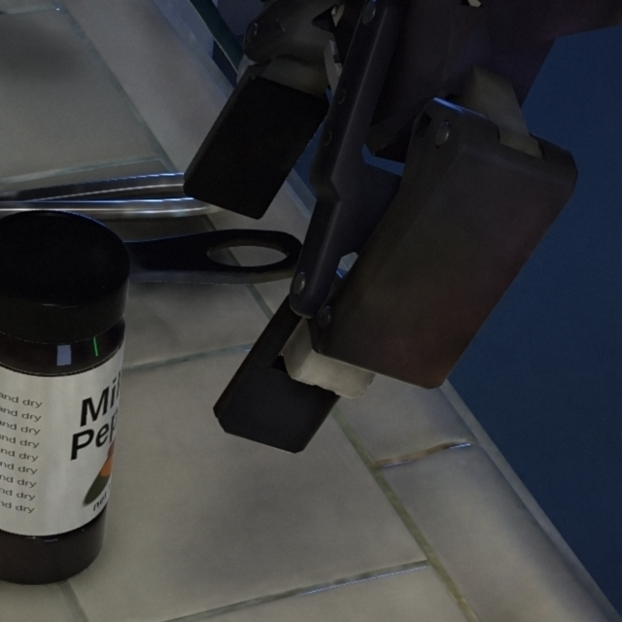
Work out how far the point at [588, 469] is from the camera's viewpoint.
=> 223.7 cm
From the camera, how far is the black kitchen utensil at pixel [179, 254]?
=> 84.0 cm
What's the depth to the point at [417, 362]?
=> 50.4 cm
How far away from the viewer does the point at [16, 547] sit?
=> 73.6 cm
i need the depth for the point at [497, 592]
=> 76.9 cm
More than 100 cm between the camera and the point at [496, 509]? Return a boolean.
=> false
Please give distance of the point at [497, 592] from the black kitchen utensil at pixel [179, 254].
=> 16.1 cm
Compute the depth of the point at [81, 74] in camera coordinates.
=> 96.5 cm
